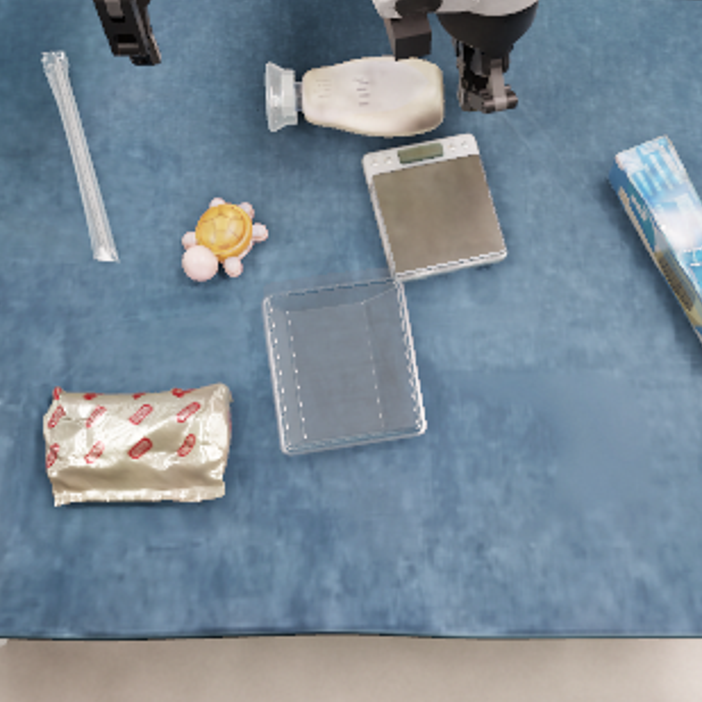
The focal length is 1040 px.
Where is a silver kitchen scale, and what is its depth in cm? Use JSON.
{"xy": [423, 185], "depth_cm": 91.1}
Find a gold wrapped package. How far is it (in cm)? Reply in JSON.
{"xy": [87, 462], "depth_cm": 82.7}
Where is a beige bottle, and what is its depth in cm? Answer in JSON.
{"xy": [369, 98], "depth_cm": 89.6}
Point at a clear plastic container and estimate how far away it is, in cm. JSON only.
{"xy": [326, 355], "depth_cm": 85.9}
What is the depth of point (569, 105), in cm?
95.6
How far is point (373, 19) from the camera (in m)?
0.967
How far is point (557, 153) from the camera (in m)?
0.944
